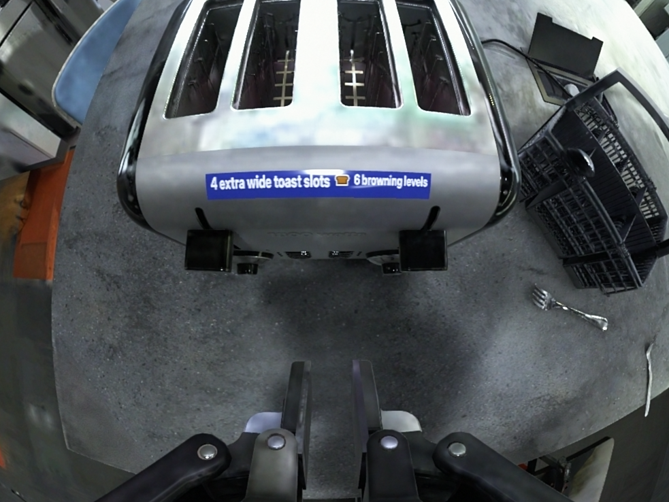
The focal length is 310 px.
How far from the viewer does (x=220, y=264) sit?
0.179m

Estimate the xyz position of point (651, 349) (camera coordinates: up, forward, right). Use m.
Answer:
(-0.186, 0.328, 0.592)

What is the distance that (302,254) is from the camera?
277 mm

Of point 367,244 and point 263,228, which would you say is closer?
point 263,228

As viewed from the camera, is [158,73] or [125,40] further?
[125,40]

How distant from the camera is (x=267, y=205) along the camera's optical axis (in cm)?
16.7

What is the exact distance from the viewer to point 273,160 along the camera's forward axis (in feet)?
0.519

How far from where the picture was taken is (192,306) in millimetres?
323

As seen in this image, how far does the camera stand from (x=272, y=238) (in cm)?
21.4

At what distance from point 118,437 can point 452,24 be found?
0.590m

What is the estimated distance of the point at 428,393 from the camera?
31.5cm

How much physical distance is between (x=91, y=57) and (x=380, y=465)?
997mm

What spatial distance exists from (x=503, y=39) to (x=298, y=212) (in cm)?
56.7

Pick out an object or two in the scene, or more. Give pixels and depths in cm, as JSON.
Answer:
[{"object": "silver fork", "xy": [598, 321], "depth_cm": 33.1}, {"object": "black silver toaster", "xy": [258, 170], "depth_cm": 15.8}]

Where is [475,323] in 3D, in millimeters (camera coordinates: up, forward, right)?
(-86, 331, 167)

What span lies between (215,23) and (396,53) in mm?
175

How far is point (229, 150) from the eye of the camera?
15.8 centimetres

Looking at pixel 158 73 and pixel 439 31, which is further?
pixel 439 31
